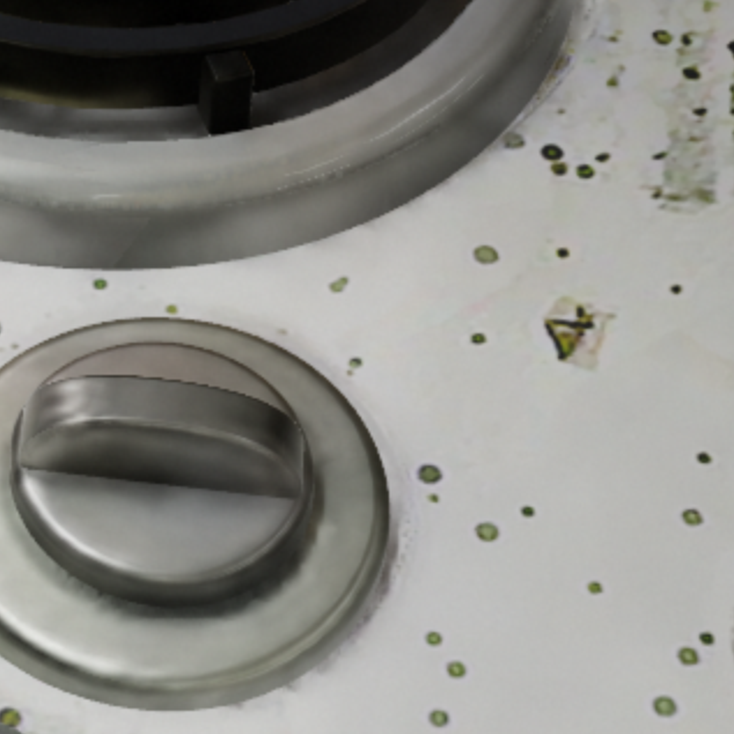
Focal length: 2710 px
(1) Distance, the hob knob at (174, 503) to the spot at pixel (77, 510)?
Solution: They're about 0.4 in apart.
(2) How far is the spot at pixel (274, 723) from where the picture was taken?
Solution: Approximately 11.8 in.
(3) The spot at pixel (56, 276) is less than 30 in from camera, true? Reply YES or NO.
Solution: YES
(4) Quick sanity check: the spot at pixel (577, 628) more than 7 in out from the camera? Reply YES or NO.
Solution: YES
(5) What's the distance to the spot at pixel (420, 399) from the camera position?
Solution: The depth is 13.1 in.
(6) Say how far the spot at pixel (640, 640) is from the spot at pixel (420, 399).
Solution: I'd say 1.7 in.
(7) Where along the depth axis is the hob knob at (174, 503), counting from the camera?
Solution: Close to 12.0 in.
